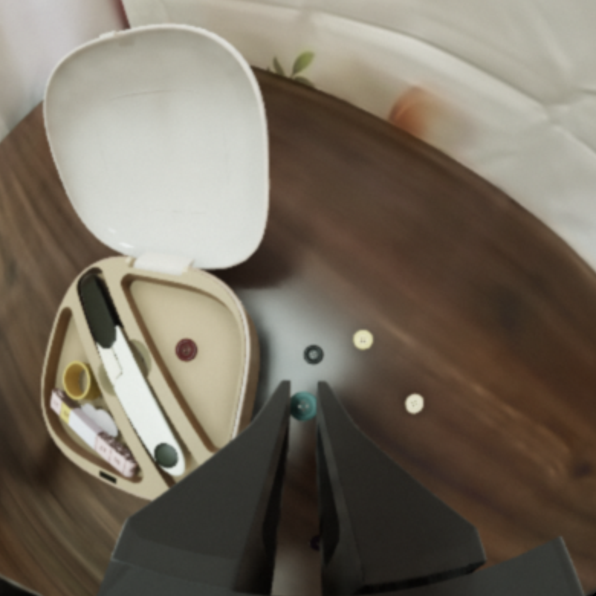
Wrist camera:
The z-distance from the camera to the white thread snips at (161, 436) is 12 cm.
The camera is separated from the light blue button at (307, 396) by 11 cm.
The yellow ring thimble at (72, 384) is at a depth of 13 cm.
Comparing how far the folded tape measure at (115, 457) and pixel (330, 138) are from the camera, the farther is pixel (330, 138).
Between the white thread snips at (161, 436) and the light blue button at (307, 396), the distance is 7 cm.
